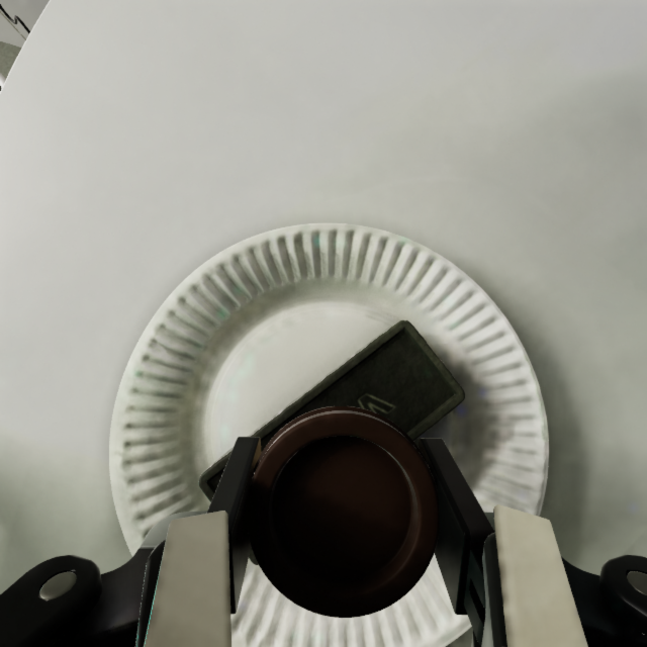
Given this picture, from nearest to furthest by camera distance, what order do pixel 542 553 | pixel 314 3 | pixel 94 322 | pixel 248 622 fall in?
pixel 542 553, pixel 248 622, pixel 94 322, pixel 314 3

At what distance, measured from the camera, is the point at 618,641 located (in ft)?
0.20

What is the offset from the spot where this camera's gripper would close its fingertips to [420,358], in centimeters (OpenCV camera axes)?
(4.2, -2.7, 6.2)

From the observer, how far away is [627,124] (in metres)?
0.22

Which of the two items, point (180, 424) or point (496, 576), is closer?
point (496, 576)

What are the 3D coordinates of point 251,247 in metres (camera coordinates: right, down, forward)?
(-0.039, -0.041, 0.196)

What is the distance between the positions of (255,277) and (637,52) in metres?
0.28

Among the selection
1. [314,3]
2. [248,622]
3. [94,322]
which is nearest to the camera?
[248,622]

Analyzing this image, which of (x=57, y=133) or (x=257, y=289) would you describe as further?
(x=57, y=133)

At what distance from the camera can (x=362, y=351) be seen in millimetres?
177

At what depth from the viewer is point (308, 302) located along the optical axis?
21.2 centimetres

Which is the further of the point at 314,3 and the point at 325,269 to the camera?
the point at 314,3

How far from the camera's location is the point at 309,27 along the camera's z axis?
0.759ft

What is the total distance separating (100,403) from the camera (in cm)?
20.8

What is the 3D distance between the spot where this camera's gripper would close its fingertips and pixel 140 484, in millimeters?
128

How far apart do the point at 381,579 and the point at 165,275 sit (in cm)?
18.8

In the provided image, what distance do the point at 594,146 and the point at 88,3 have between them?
32.8cm

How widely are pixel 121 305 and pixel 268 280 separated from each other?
8.8 cm

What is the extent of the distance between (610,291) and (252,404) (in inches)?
8.52

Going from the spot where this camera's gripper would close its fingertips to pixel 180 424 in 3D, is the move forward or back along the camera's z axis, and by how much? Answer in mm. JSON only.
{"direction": "forward", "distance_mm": 84}

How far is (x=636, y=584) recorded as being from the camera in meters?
0.06

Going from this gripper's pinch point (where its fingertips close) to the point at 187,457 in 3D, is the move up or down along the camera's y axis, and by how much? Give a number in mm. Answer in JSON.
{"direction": "down", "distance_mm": 29}

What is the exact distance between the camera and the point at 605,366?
0.21 metres

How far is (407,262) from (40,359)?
214 mm

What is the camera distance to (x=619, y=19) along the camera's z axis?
0.760 ft

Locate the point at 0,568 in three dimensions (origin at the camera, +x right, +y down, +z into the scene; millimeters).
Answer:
(-175, 133, 199)

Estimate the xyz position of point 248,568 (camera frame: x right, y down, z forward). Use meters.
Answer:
(-0.039, 0.128, 0.192)
